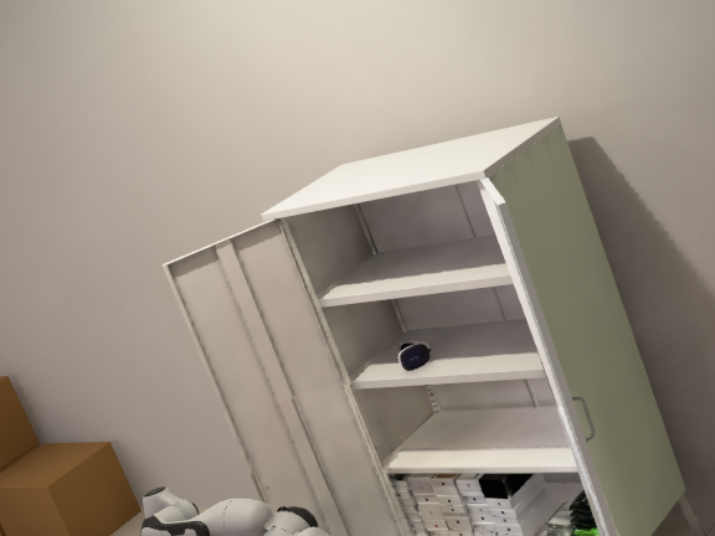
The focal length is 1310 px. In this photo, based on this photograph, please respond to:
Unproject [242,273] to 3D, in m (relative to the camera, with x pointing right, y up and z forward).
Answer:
(-0.332, -0.016, 3.793)

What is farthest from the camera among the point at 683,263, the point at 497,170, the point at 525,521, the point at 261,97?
the point at 261,97

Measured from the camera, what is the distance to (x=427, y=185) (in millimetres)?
3389

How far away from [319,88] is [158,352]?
5.106 ft

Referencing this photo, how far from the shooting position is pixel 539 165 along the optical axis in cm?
344.8

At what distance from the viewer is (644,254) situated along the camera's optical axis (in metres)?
3.653

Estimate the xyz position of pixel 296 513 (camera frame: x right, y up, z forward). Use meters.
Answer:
(-0.163, -0.652, 3.489)

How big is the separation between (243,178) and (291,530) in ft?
4.732

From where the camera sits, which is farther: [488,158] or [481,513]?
[481,513]

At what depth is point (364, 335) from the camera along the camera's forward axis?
4.071 m

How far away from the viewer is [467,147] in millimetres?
3614

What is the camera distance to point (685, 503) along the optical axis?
3.829 m

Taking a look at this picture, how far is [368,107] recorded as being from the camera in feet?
13.162

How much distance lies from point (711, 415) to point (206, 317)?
4.831 ft

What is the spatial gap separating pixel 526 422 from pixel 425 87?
3.425 feet

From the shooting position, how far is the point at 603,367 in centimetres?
357.1
